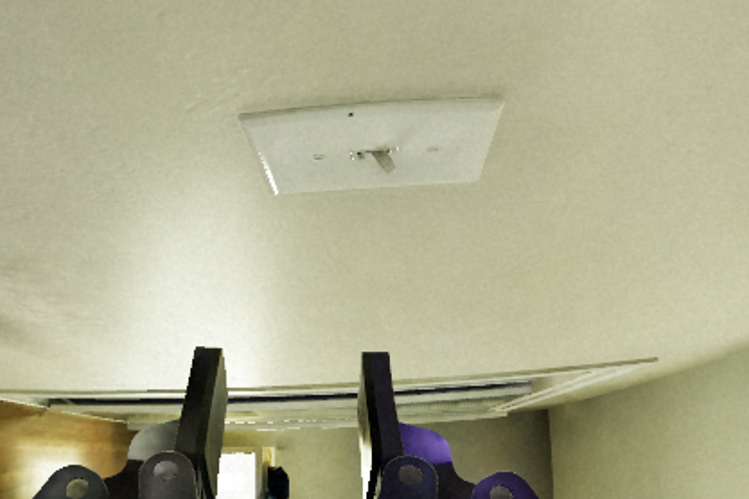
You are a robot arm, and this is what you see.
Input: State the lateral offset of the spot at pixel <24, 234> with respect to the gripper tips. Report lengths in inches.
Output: left: 7.9 inches
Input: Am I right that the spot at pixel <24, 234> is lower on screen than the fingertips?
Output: no
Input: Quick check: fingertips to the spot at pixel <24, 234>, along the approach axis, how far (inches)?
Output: approx. 8.3 inches
